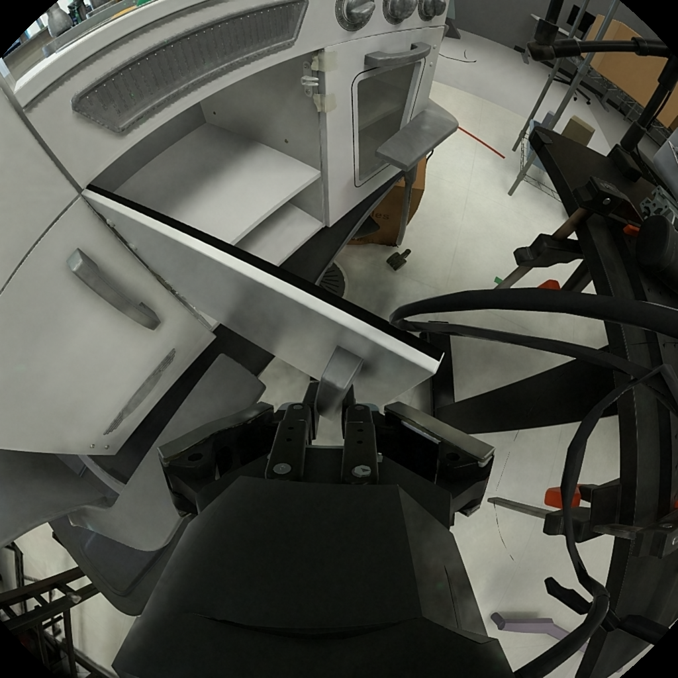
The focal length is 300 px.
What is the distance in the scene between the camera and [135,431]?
41.3 cm

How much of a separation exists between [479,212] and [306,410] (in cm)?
133.8

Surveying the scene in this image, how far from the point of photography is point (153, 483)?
214 millimetres

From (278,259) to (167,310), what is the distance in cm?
19.8

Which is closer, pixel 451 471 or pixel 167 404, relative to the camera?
pixel 451 471

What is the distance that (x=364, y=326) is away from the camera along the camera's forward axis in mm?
107

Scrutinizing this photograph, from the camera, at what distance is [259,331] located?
0.695ft

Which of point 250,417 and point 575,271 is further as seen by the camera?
point 575,271

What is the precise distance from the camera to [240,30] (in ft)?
0.416

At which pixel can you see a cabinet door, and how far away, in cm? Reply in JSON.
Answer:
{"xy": [341, 336], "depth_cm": 12.0}

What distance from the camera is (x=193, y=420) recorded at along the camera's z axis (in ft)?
0.763

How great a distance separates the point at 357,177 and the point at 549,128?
1.080 m

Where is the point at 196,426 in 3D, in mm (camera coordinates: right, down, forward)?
(-121, 75, 231)

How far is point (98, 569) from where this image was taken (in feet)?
1.431

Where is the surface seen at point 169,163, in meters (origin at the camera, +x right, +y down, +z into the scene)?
(-0.270, -0.281, 0.376)

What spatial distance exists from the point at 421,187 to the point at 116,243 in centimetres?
78.3

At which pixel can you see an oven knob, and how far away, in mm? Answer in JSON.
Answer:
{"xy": [357, 10], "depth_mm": 160}

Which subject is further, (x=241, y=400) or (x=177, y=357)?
(x=177, y=357)

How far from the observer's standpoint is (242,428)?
125mm
